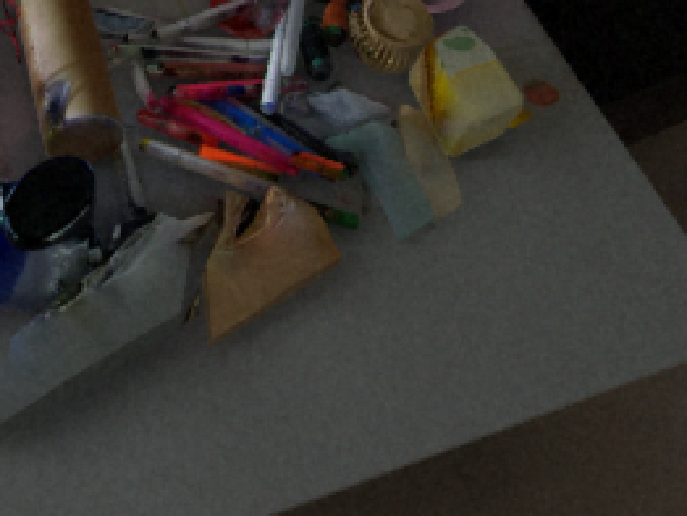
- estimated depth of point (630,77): 117.3 centimetres
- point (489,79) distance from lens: 77.8 centimetres
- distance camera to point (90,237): 61.5 centimetres
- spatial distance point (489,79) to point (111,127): 33.6 centimetres
